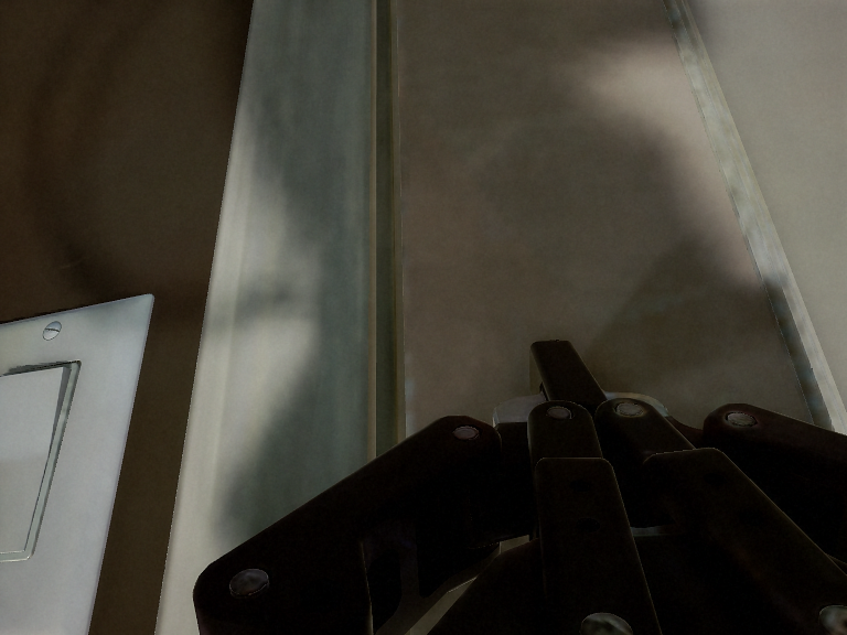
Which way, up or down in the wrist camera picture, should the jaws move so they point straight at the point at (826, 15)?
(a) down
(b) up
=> (b) up
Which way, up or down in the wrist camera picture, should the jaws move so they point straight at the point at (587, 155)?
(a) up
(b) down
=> (a) up
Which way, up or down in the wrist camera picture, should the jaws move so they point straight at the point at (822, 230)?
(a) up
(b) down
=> (a) up
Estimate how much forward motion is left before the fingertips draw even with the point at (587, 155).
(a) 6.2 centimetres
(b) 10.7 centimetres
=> (a) 6.2 centimetres
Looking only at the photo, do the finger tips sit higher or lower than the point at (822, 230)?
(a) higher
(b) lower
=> (b) lower
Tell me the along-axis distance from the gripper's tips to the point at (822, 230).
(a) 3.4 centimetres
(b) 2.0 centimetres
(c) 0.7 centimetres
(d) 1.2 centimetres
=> (a) 3.4 centimetres
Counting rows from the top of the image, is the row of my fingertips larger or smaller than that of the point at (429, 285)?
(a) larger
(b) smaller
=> (a) larger
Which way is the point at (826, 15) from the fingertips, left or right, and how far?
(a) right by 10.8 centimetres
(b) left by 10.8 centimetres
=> (a) right by 10.8 centimetres
